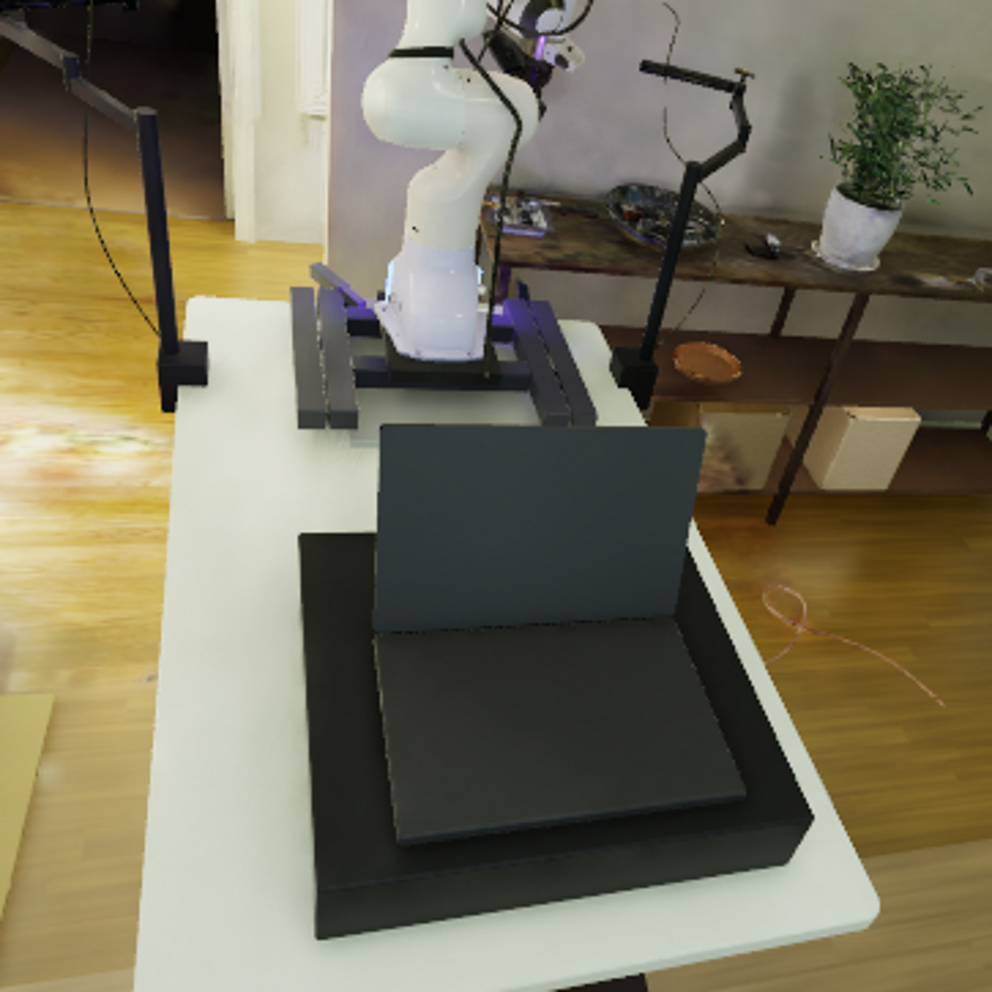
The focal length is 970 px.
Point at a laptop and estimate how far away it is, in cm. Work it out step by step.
Pixel: (624, 750)
Opposite edges: (528, 426), (570, 821)
Apparent size = √((570 − 528)² + (821 − 426)²) = 397 px
Actual size ≈ 38.3 cm
Depth = focal length × actual size / apparent size = 970 × 38.3 / 397 = 93.6 cm
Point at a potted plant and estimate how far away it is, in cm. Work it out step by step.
Pixel: (856, 219)
Opposite edges: (872, 269), (905, 71)
Apparent size = √((905 − 872)² + (269 − 71)²) = 201 px
Actual size ≈ 45.7 cm
Depth = focal length × actual size / apparent size = 970 × 45.7 / 201 = 220.5 cm
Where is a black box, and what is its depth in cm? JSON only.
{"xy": [351, 892], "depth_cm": 82.5}
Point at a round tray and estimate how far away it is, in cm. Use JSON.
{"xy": [638, 192], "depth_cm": 232.1}
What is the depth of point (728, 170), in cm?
236.7
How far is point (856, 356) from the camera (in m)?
2.737
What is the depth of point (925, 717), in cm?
231.2
